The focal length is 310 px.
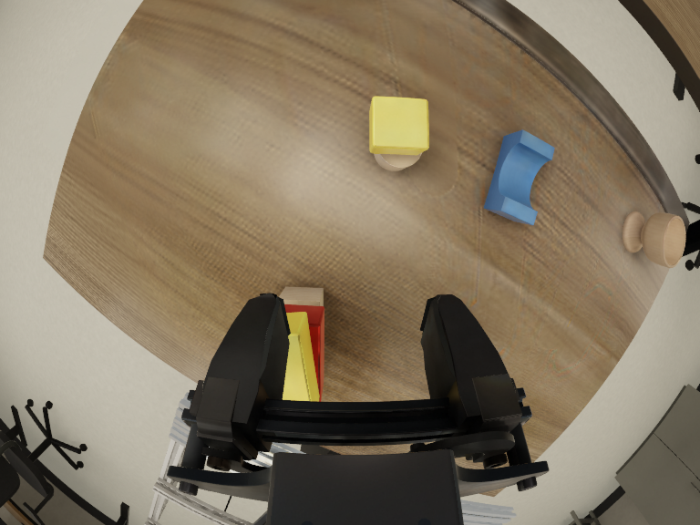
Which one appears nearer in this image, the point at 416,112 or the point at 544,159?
the point at 416,112

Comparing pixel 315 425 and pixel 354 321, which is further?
pixel 354 321

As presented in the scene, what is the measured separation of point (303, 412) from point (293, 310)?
0.118 metres

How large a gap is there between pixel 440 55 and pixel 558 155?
0.126 meters

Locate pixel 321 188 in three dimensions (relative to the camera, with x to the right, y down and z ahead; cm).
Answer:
(-2.0, -5.3, 21.3)

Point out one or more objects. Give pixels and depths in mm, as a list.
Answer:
- wooden cylinder (395, 160): 179 mm
- blue arch (528, 158): 187 mm
- yellow block (402, 123): 148 mm
- wooden block (302, 293): 215 mm
- wooden egg cup (657, 233): 167 mm

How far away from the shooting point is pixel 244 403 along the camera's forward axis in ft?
0.225

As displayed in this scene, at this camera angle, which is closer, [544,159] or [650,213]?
[544,159]

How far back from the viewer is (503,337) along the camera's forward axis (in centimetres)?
24.0

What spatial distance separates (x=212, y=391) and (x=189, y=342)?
207 mm

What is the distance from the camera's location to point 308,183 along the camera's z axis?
212 millimetres

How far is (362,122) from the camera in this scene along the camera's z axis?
7.96 inches

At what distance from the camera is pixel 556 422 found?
26.7 cm

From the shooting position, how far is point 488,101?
19.6cm

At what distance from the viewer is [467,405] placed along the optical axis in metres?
0.067

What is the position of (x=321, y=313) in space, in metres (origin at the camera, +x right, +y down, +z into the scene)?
(-0.018, 0.031, 0.189)

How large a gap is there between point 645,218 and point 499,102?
21.0 centimetres

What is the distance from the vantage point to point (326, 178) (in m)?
0.211
